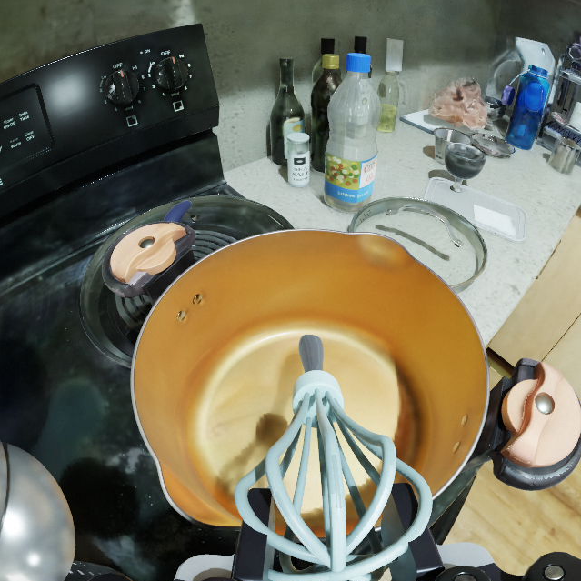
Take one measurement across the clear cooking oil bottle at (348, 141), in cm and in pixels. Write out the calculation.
Real span ≈ 8.1 cm
Opposite edges: (328, 140), (376, 143)
Span in the image = √((376 - 328)² + (143 - 140)²) = 48 px
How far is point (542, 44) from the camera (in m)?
0.876
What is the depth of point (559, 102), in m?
0.960
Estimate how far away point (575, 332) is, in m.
0.878
